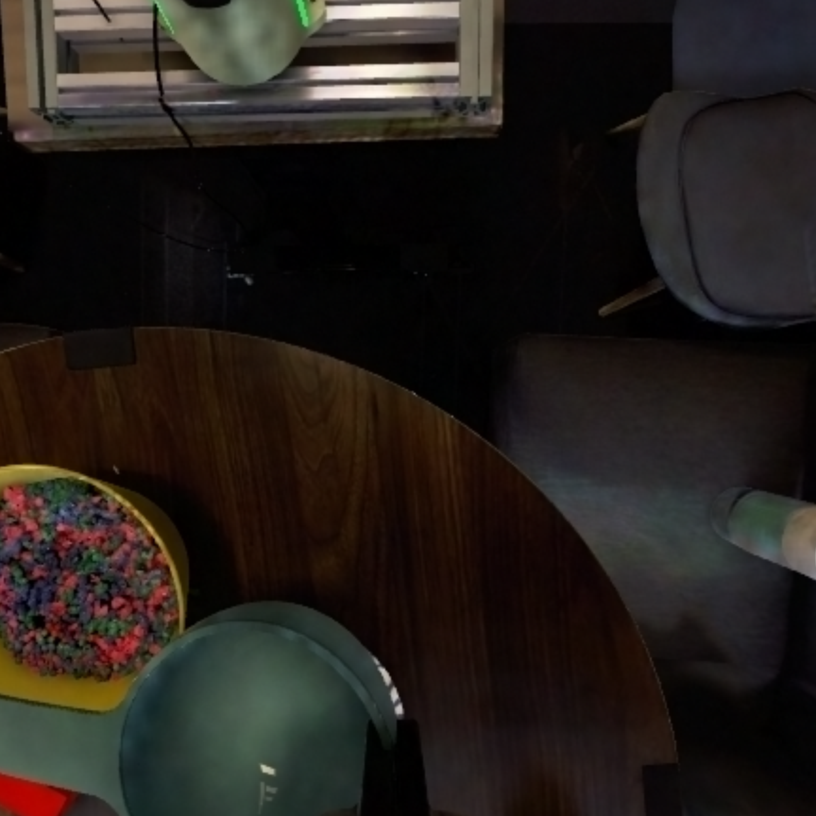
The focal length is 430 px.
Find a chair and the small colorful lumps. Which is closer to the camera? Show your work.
Chair: at (805, 144), depth ≈ 82.6 cm
Small colorful lumps: at (68, 501), depth ≈ 27.5 cm
Compare the depths: 27.5 < 82.6
Closer: small colorful lumps
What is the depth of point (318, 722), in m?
0.15
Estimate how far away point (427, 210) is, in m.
1.34
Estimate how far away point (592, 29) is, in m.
1.29
